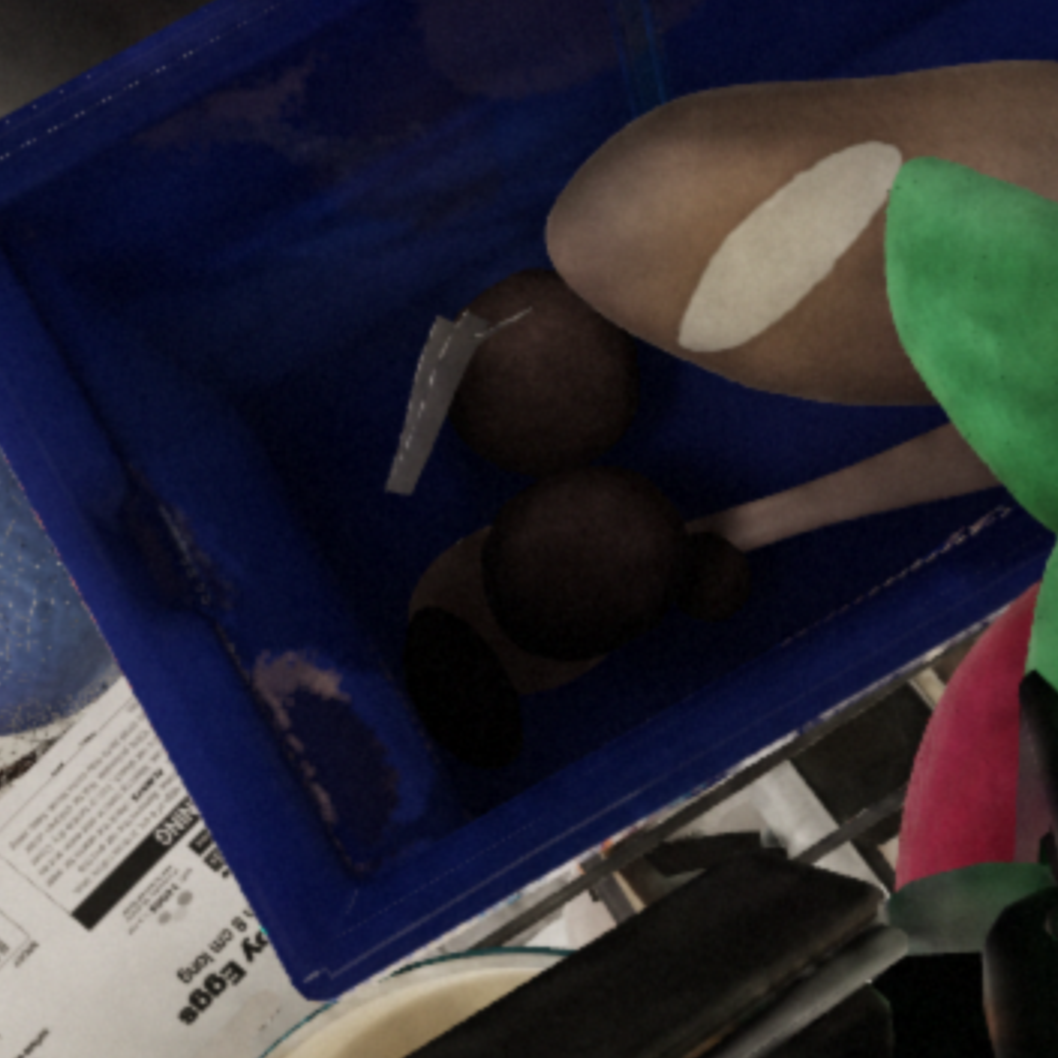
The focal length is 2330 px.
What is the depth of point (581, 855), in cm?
32.4
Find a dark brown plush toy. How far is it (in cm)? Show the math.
Position in the image: (611, 560)
Endpoints: (458, 313), (627, 642)
Span in pixels = sqrt((627 - 458)^2 + (642 - 313)^2) = 370 px
True span: about 6.7 cm
Depth = focal length * true span / span in pixels = 2330 * 6.7 / 370 = 42.2 cm
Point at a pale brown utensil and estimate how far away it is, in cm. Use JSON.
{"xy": [927, 464], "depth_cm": 45.2}
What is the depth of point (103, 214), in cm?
35.7
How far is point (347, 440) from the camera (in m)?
0.459
